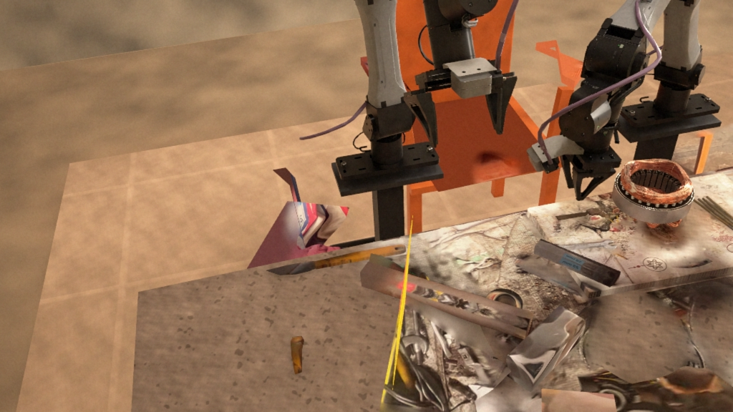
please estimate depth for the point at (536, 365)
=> 0.916 m
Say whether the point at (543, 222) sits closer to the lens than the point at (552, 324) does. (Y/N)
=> N
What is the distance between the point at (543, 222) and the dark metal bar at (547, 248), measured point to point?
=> 0.092 m
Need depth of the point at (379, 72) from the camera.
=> 1.165 m
